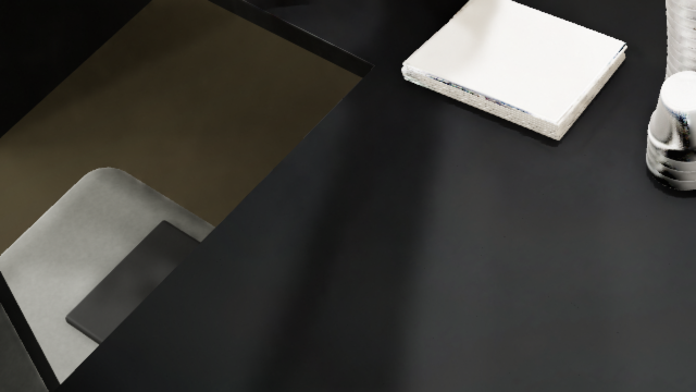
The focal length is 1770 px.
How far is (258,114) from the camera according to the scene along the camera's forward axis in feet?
7.154

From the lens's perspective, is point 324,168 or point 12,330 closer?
point 324,168

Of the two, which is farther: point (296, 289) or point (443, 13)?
point (443, 13)

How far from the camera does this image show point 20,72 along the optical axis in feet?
7.202

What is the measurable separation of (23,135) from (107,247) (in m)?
0.438

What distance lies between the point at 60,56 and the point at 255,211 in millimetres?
991

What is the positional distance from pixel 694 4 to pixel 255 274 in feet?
1.190

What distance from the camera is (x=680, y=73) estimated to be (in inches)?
48.54

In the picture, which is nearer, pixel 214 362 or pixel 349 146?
pixel 214 362

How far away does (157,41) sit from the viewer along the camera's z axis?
2.284m

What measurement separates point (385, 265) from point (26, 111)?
107.7cm

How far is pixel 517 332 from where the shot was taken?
1.213 m

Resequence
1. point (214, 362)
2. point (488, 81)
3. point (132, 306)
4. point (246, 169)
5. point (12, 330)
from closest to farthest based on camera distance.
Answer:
point (214, 362) < point (488, 81) < point (12, 330) < point (132, 306) < point (246, 169)

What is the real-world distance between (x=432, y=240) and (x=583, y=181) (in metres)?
0.119

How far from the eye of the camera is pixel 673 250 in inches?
48.58

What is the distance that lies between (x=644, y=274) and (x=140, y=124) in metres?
1.089

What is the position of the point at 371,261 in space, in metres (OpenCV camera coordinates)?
(0.017, 0.047, 1.268)

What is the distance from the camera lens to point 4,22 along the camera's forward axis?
213.4 centimetres

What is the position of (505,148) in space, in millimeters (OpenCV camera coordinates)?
(117, -35, 1313)

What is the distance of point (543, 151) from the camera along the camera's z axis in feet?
4.282

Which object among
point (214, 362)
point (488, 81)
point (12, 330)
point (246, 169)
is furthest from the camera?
point (246, 169)

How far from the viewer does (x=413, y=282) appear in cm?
125.1

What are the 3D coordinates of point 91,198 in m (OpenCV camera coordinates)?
(-0.271, 0.003, 1.876)
